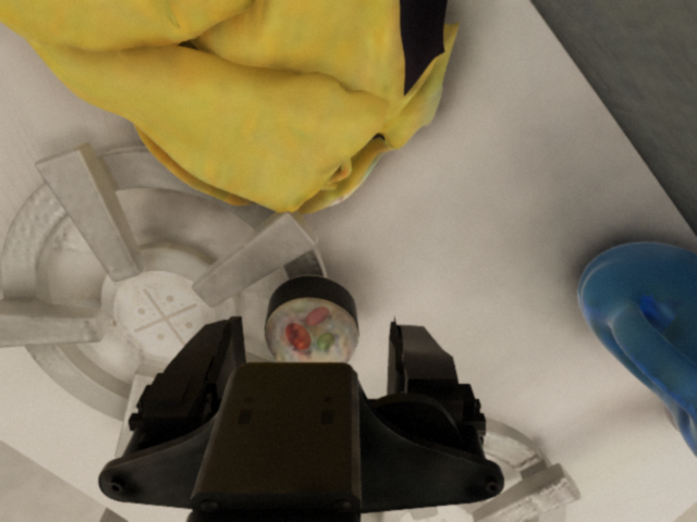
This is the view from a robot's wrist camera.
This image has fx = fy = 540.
Of point (590, 274) and point (34, 372), the one sitting further away is point (34, 372).
The sushi roll toy at pixel (297, 321) sits 19 centimetres from the camera.
The additional distance from the camera to point (344, 275), beyond point (628, 313), is 5 centimetres.
Checking point (106, 206) against point (224, 49), the one with less depth is point (224, 49).
The camera is separated from point (314, 516) by 9 centimetres.
